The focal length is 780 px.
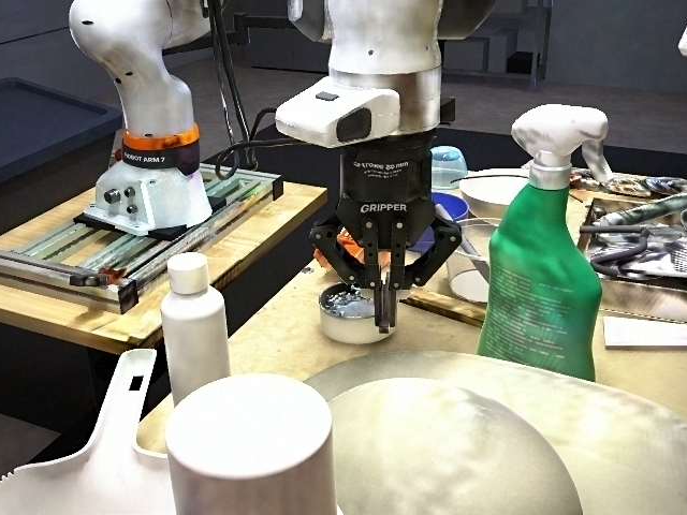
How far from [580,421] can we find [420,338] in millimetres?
293

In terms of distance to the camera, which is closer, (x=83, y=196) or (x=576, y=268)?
(x=576, y=268)

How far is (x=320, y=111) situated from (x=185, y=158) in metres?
0.734

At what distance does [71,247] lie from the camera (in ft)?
4.251

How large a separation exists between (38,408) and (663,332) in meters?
1.914

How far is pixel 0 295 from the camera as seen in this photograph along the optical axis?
118.0 centimetres

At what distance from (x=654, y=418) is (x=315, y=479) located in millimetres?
347

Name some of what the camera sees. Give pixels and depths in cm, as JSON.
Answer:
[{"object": "flat brown stick", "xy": [447, 309], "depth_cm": 85.8}, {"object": "green spray bottle", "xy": [552, 304], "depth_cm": 68.4}]

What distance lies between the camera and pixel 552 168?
648 millimetres

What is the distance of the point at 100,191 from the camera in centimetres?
131.7

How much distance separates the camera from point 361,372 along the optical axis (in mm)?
665

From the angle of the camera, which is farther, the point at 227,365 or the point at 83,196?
the point at 83,196

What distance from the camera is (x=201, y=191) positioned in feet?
4.292

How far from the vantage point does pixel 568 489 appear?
431 mm

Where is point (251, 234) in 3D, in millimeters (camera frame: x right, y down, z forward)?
(-162, -41, 1373)

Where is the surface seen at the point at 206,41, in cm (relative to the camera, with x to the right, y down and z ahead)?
(-28.6, -45.2, 161.9)

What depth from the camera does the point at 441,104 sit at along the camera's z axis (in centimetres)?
67.3

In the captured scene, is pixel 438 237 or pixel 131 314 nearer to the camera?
pixel 438 237
